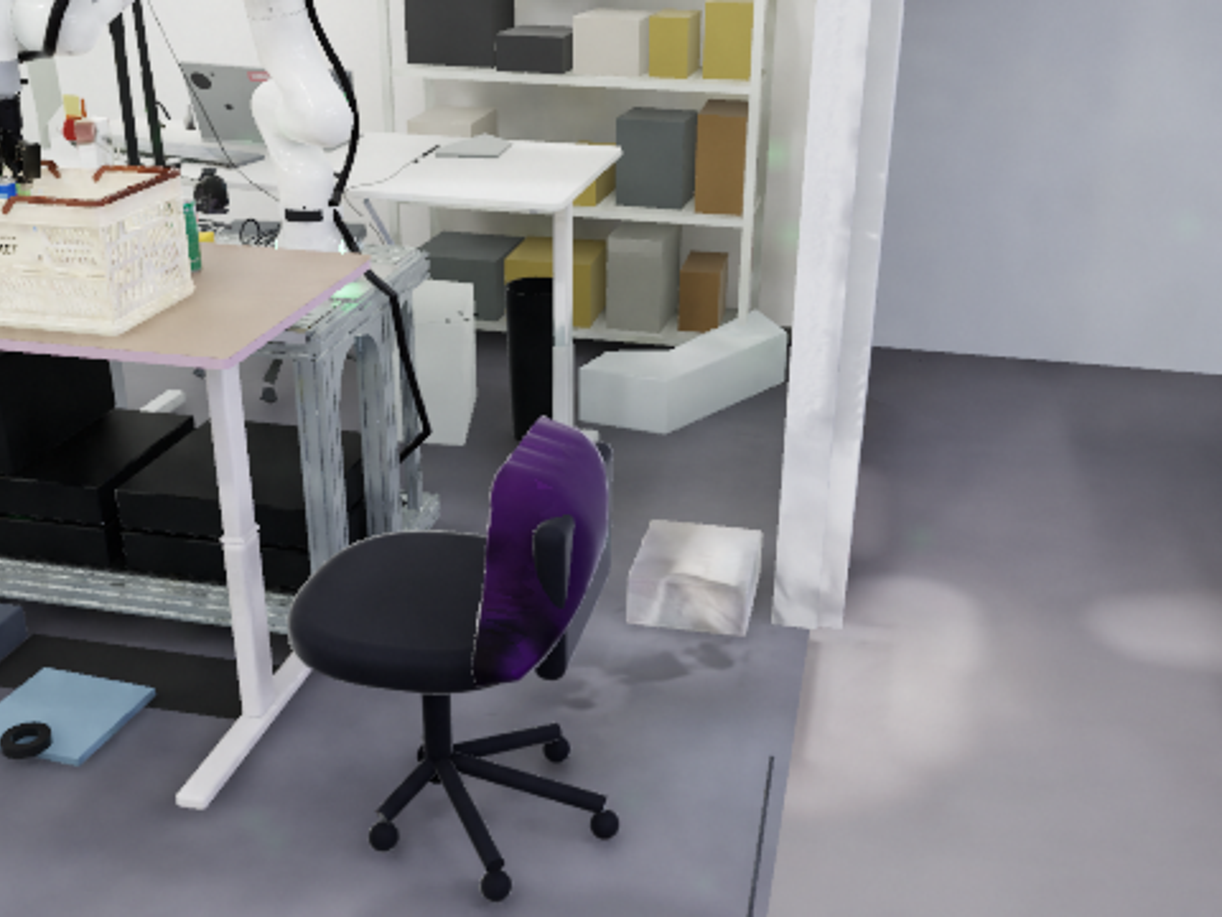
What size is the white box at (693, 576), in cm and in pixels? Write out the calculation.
Actual size: about 27.8 cm
Edges: (631, 569), (755, 584)
Size in pixels = sqrt((755 - 631)^2 + (584 - 569)^2) = 125 px
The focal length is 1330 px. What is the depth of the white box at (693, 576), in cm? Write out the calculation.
Distance = focal length * actual size / size in pixels = 1330 * 27.8 / 125 = 295.8 cm
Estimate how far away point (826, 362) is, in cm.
273.7
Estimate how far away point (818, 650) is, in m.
2.908
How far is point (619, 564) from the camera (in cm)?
325.3
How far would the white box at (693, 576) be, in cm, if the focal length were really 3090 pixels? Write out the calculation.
Distance = focal length * actual size / size in pixels = 3090 * 27.8 / 125 = 687.2 cm
